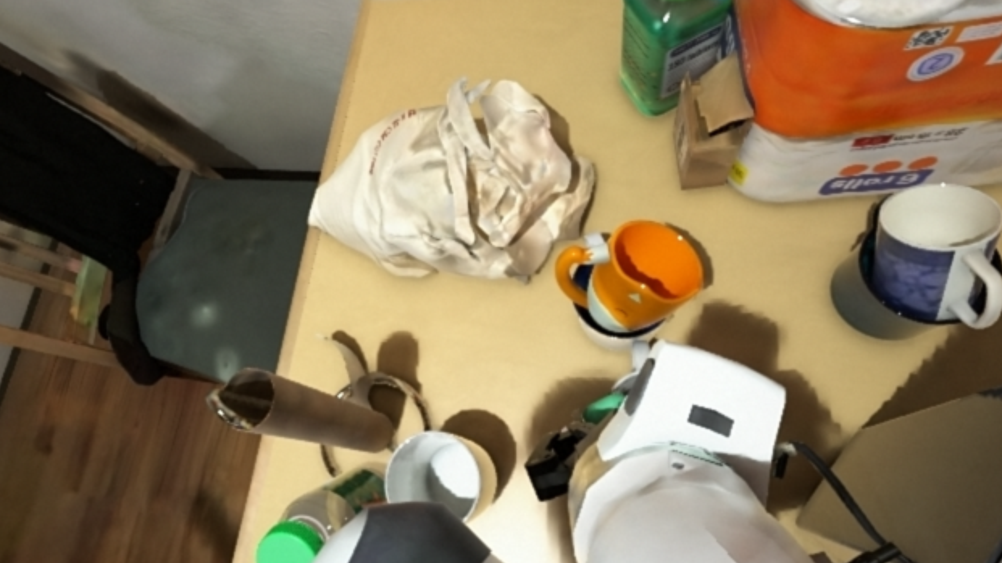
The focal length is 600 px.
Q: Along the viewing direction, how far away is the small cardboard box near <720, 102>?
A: approximately 56.8 centimeters
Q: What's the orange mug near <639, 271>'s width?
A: approximately 11.6 centimeters
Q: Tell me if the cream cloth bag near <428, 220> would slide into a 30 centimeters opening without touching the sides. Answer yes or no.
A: yes
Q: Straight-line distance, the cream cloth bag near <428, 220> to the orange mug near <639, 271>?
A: approximately 21.6 centimeters
